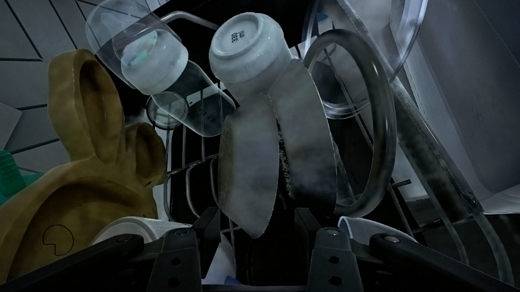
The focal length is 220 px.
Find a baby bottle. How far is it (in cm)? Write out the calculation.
Location: (198, 108)
Endpoints: (173, 117), (210, 80)
Size in pixels = sqrt((210 - 173)**2 + (117 - 80)**2) = 52 px
Actual size ~ 5.8 cm
Depth = focal length * actual size / size in pixels = 220 * 5.8 / 52 = 24.5 cm
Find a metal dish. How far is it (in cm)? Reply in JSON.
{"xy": [316, 159], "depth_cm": 13.4}
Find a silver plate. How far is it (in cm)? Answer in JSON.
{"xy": [249, 150], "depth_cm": 15.9}
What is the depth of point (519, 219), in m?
0.338
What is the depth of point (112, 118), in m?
0.238
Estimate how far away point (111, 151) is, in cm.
21.5
